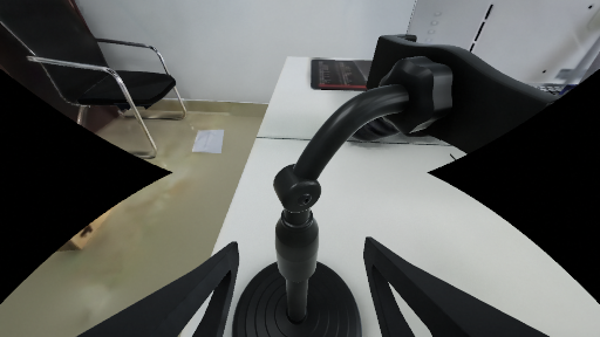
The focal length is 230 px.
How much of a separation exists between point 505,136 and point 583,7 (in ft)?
2.002

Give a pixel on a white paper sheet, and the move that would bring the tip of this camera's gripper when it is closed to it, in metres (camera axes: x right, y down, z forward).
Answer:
(206, 141), offset (-0.721, -0.257, 1.625)

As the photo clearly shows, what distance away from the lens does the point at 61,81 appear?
135.6 centimetres

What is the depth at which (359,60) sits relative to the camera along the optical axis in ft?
2.775

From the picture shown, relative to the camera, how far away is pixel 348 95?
1.984 feet

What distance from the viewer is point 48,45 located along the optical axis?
129.0cm

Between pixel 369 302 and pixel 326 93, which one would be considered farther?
pixel 326 93

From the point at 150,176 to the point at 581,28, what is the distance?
2.104ft

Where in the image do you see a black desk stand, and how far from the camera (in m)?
(418, 75), 0.078 m

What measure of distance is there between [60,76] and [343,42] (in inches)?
70.60

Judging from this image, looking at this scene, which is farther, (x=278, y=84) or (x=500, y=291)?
(x=278, y=84)

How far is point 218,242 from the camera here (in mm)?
269

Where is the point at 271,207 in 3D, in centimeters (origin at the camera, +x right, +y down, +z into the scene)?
(-3.9, 5.4, 31.0)

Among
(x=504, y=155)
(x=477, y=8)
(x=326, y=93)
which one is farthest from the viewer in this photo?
(x=326, y=93)

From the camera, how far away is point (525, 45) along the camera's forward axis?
40.1 centimetres

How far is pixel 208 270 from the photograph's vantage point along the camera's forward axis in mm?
88

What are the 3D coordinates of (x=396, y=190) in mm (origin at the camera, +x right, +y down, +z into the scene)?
(144, 32, 338)

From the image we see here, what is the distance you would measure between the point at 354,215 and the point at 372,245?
0.641ft

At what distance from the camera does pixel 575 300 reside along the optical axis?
0.736 ft

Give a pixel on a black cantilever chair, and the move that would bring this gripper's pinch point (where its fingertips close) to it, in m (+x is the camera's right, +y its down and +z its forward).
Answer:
(69, 64), offset (-1.221, -0.594, 1.075)
